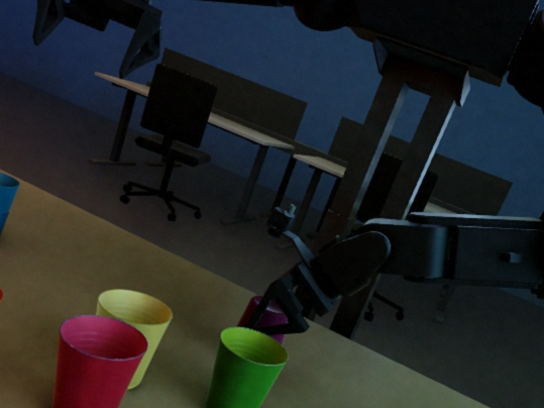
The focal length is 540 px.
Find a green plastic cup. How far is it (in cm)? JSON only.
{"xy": [242, 365], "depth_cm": 53.7}
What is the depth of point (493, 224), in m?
0.602
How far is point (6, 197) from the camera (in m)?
0.764
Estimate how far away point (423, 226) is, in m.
0.602
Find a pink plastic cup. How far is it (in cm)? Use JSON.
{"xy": [82, 363], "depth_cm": 44.8}
